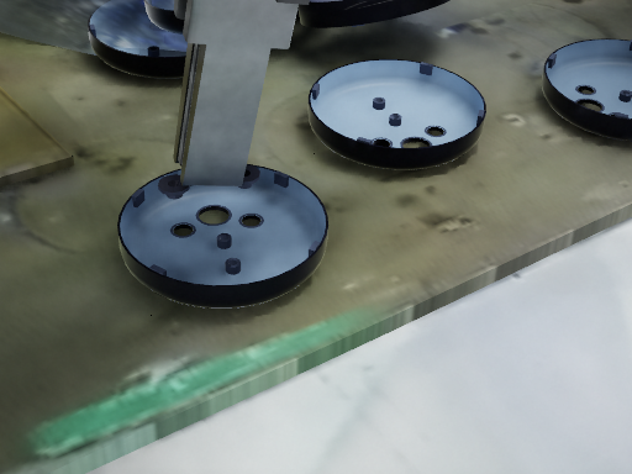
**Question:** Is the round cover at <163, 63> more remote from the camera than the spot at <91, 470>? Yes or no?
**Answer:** Yes

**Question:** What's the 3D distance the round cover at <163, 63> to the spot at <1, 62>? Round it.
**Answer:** 7 centimetres

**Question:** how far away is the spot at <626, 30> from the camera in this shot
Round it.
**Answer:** 49 centimetres

